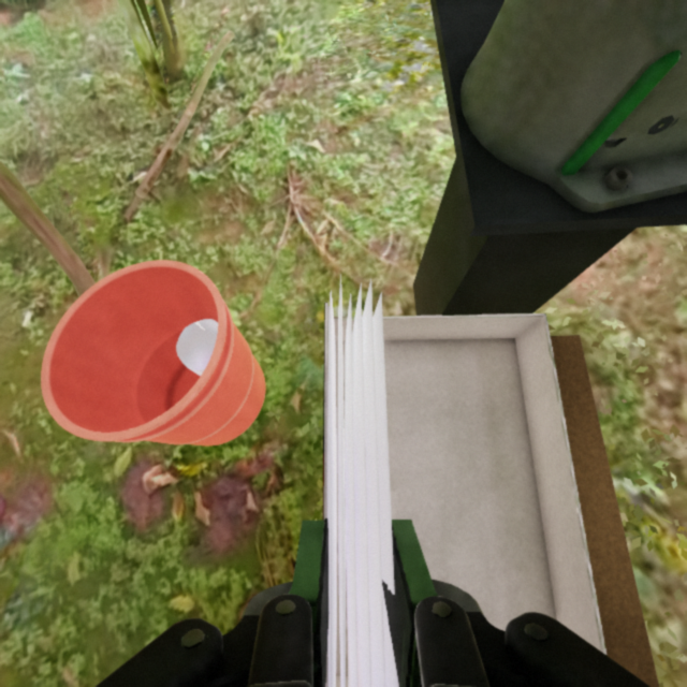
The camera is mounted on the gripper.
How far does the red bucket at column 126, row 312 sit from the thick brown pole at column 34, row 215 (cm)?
About 24.6 cm.
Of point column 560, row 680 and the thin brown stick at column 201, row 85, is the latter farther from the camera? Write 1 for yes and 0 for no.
1
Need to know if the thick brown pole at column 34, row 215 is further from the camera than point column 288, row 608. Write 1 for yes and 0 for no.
1
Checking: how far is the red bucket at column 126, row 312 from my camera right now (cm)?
The red bucket at column 126, row 312 sits about 64.7 cm away.
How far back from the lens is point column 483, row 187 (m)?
Depth: 0.252 m.
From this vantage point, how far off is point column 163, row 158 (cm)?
Looks like 102.9 cm.
